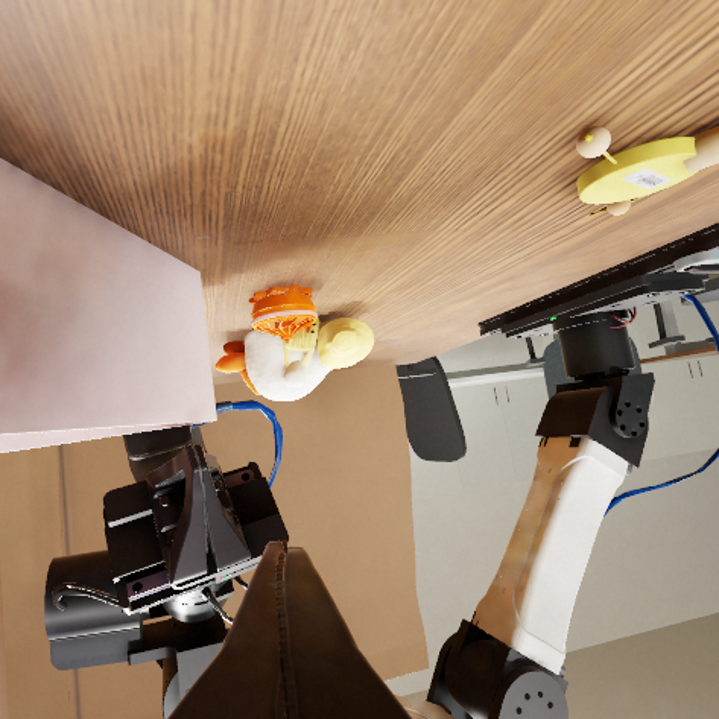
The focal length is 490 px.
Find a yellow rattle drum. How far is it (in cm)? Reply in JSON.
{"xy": [642, 174], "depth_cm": 22.4}
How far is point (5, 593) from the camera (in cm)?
83.6
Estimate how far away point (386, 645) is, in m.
0.941
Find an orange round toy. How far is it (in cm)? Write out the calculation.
Position in the image: (271, 316)
Edges: (252, 318), (314, 311)
Size in the image = √((314 - 252)² + (318 - 311)²) = 62 px
Real size ≈ 4.6 cm
Distance from the camera = focal length · real size / size in the image = 490 · 4.6 / 62 = 36.4 cm
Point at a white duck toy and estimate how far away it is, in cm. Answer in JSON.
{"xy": [335, 348], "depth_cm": 44.8}
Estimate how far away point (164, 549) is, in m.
0.267
